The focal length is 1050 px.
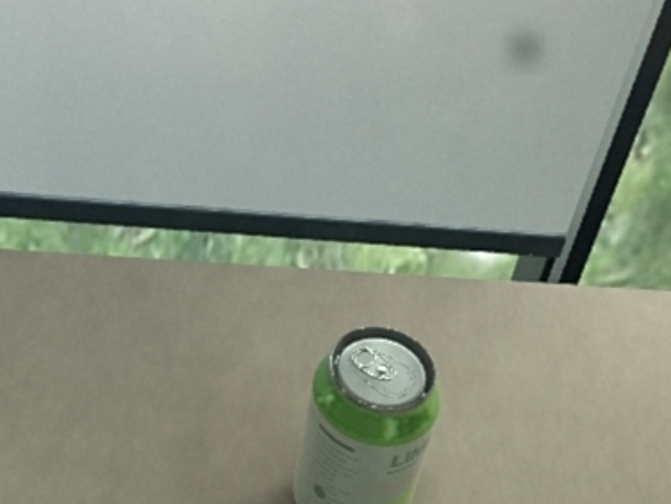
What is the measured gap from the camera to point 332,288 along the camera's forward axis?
0.730 metres

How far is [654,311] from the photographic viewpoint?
760 mm

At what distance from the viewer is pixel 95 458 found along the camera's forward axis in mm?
604

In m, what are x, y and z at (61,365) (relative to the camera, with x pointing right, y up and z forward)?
(-0.168, -0.069, 0.647)

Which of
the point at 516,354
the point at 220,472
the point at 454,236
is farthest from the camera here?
the point at 454,236

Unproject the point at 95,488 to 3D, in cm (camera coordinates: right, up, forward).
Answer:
(-13.3, -13.0, 59.0)

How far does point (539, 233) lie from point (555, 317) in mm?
274

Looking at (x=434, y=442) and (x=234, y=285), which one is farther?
(x=234, y=285)

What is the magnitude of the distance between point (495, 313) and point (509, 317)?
10mm

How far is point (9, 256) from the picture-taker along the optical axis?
70.8 centimetres

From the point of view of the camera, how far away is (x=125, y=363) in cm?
65.6

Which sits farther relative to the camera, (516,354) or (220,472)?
(516,354)

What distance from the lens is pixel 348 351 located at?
539 mm

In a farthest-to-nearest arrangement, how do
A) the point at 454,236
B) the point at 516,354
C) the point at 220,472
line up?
the point at 454,236, the point at 516,354, the point at 220,472

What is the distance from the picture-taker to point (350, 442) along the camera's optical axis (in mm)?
522

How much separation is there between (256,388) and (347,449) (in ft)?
0.466

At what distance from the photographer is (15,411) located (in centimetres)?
61.8

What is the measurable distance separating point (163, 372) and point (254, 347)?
62mm

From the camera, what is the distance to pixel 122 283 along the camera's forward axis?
27.75 inches

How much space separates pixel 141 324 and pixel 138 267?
5.3 centimetres

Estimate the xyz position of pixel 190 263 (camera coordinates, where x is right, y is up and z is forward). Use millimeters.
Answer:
(-101, -8, 728)

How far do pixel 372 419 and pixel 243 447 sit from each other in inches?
5.29
